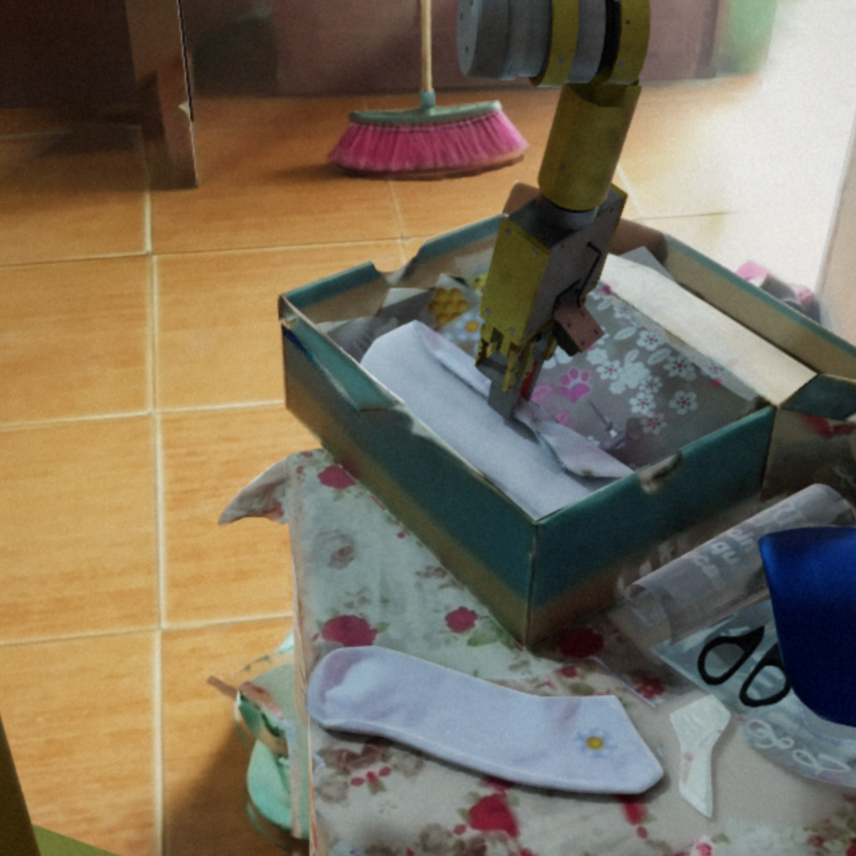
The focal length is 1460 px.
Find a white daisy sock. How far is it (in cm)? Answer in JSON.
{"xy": [456, 717], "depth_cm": 103.2}
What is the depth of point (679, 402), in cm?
115.8
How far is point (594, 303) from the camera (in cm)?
123.7
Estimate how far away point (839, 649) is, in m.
1.01
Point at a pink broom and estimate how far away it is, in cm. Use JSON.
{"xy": [401, 146], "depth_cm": 297.7}
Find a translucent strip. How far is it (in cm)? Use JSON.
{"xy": [697, 776], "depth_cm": 100.6}
